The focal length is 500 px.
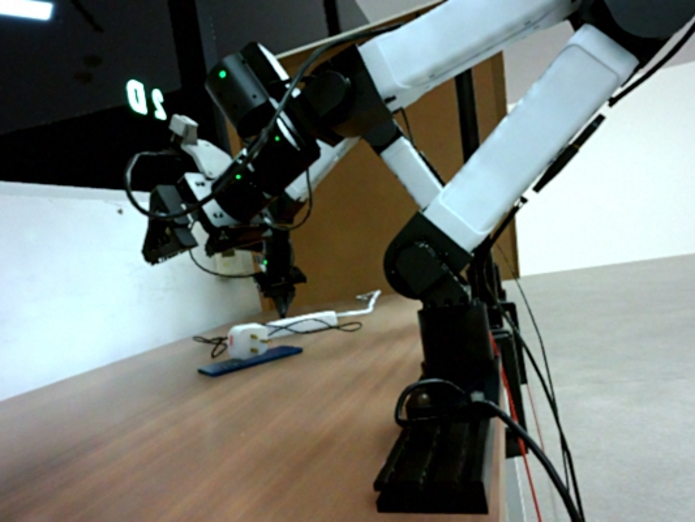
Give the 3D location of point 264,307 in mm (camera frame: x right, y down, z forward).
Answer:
(-282, 157, 1702)

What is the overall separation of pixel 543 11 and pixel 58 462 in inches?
22.96

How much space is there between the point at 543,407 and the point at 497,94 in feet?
5.400

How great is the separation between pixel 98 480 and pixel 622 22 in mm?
540

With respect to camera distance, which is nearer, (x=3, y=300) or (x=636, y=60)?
(x=636, y=60)

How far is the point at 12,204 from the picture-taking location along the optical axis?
2.951 ft

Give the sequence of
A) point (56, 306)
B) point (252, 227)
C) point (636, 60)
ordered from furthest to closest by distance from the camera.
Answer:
point (56, 306)
point (252, 227)
point (636, 60)

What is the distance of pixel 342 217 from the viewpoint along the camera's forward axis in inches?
62.66

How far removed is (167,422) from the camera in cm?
54.4

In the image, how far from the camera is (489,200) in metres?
0.424

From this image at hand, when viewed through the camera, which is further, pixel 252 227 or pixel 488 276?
pixel 488 276

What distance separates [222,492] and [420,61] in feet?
1.226

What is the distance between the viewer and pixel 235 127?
19.20 inches

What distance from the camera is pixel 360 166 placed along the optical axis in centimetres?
156.1

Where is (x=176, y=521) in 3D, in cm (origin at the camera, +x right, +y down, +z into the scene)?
(-10.8, 16.5, 31.7)

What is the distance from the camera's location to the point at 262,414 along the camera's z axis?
518 millimetres

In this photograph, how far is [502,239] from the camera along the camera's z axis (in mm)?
1426

